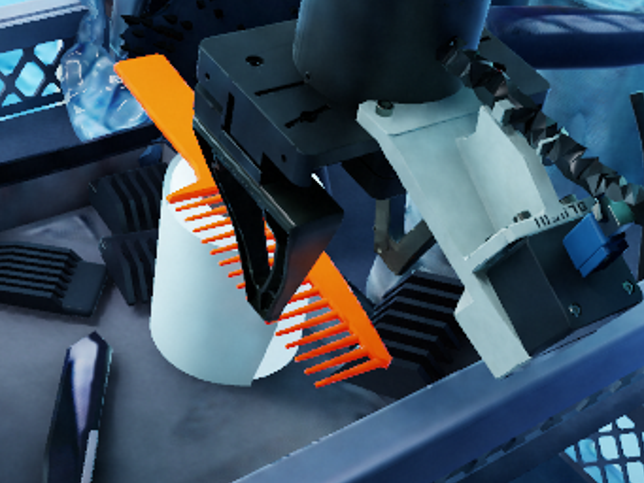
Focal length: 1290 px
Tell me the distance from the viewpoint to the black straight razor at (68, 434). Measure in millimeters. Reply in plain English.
The distance between the lens and the black straight razor at (68, 434) is 521 mm.

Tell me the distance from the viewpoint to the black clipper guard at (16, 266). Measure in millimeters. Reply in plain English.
The distance between the lens and the black clipper guard at (16, 266) is 589 mm.

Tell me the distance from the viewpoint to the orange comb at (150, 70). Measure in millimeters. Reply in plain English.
The distance between the lens and the orange comb at (150, 70) is 577 mm.

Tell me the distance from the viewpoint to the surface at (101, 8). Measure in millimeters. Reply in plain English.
The distance between the lens and the surface at (101, 8) is 689 mm.

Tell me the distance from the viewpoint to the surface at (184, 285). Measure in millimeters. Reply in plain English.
The distance between the lens and the surface at (184, 285) is 536 mm.

